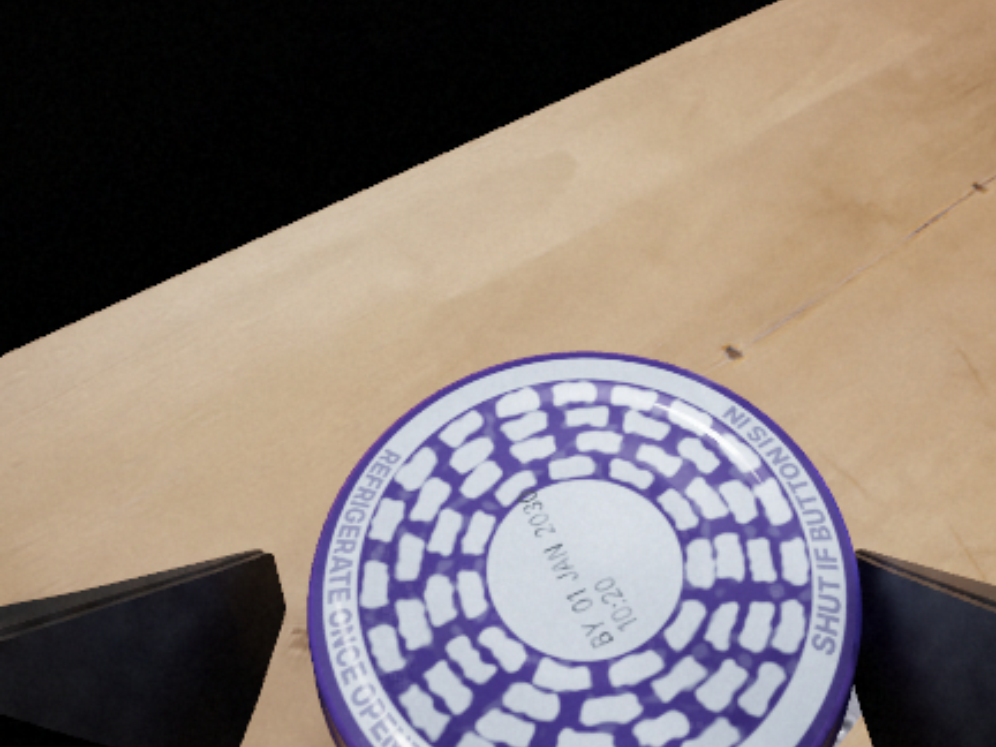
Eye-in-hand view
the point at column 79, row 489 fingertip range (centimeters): 21.1
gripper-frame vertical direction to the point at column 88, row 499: down
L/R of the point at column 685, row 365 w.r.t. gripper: right
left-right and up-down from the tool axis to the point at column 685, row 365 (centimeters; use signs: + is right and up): [3.5, -9.1]
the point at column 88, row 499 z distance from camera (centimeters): 27.9
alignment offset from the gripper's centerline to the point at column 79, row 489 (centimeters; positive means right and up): [-14.3, -10.1]
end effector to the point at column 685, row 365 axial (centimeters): 16.2
